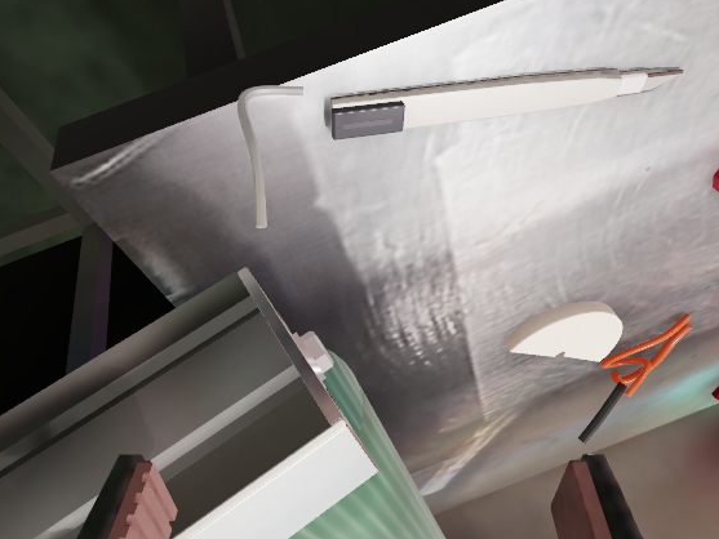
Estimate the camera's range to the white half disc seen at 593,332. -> ~365 mm.
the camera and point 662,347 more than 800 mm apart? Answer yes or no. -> No.
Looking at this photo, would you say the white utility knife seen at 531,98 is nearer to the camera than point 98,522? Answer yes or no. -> No.
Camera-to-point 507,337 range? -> ~357 mm.
